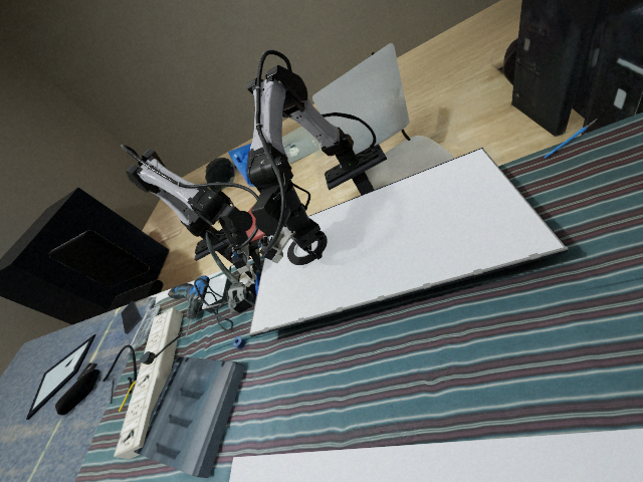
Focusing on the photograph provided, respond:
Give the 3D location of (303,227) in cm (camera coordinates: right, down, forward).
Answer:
(-4.1, -3.2, 70.1)

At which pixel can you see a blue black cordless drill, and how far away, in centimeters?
(188, 288), 103.9 centimeters

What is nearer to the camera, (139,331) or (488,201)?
(488,201)

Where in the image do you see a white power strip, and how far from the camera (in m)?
(162, 365), 0.866 m

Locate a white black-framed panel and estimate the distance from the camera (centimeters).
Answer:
(60, 373), 118.0 centimeters

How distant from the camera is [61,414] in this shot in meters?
0.994

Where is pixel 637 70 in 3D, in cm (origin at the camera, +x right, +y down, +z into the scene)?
(121.9, -65.7, 114.7)

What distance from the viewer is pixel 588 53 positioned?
146.5cm

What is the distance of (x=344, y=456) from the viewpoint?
0.517 m

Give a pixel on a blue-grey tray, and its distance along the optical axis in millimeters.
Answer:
(178, 436), 688 millimeters

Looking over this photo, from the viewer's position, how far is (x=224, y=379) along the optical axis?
0.723 m

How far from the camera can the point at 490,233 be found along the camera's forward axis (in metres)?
0.590

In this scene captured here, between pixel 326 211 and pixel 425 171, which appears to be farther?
pixel 326 211

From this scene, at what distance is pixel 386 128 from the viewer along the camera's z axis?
1699 millimetres

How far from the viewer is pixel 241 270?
0.806 m

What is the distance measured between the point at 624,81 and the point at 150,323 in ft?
6.870

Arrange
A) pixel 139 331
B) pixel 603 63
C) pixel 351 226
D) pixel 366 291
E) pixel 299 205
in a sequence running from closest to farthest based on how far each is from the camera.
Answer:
pixel 366 291, pixel 299 205, pixel 351 226, pixel 139 331, pixel 603 63

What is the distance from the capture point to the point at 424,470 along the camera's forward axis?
0.453m

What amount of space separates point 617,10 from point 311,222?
151.0 cm

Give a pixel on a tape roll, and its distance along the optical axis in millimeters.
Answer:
[292,248], 842 millimeters

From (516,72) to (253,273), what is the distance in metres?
2.069

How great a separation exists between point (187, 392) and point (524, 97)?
2347mm
